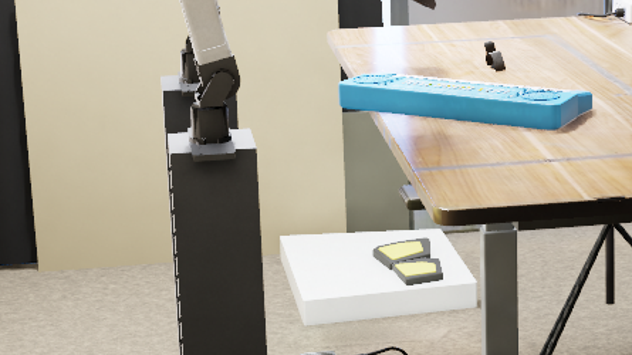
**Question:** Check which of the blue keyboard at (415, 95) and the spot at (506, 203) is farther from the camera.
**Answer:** The blue keyboard at (415, 95)

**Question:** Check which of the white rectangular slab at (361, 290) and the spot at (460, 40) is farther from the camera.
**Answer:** The white rectangular slab at (361, 290)

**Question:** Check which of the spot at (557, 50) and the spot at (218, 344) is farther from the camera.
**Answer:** The spot at (557, 50)

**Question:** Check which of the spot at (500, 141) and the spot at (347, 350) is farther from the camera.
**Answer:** The spot at (347, 350)

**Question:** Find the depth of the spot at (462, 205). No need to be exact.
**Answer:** About 2.3 m

